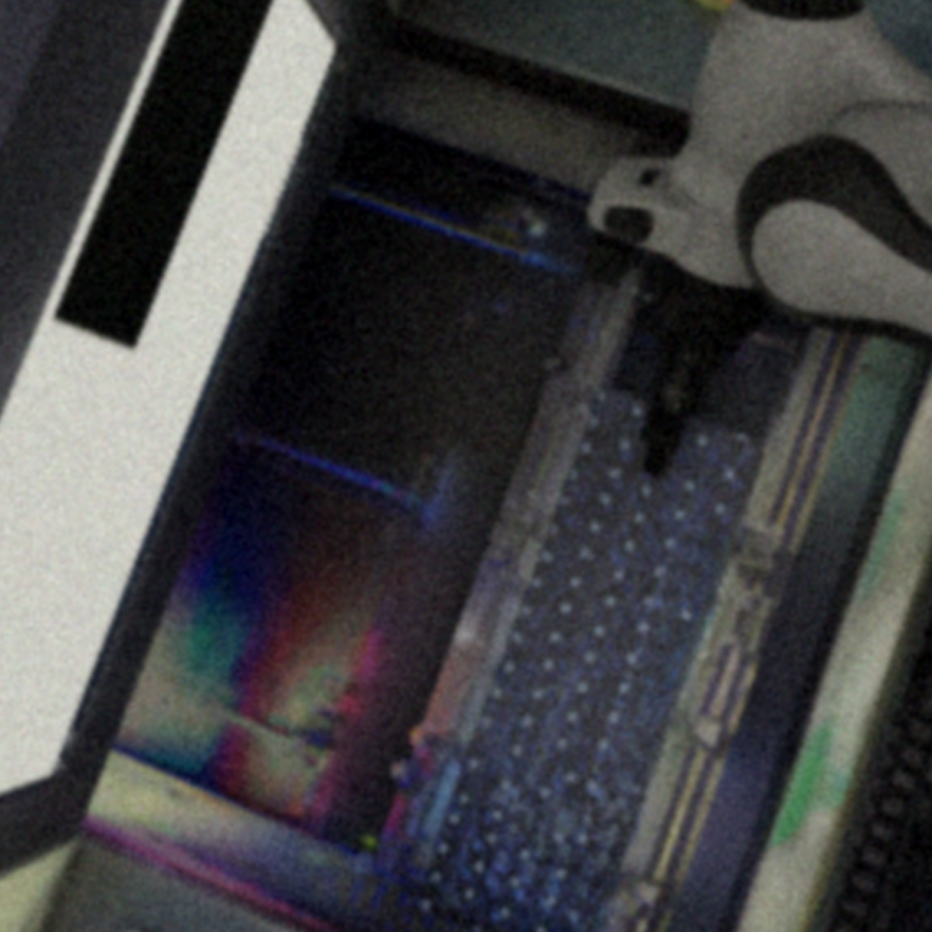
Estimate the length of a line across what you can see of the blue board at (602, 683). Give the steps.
Actual size ≈ 11.8 cm
Endpoints: (508, 649), (672, 708)
Apparent size = √((672 - 508)² + (708 - 649)²) = 174 px
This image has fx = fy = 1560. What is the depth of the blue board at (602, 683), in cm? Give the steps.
Depth = focal length · actual size / apparent size = 1560 · 11.8 / 174 = 105.8 cm
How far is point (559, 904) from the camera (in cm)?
104.4
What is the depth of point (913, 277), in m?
0.782
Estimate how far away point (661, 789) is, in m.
1.046
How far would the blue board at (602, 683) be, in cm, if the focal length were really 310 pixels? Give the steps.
Depth = focal length · actual size / apparent size = 310 · 11.8 / 174 = 21.0 cm
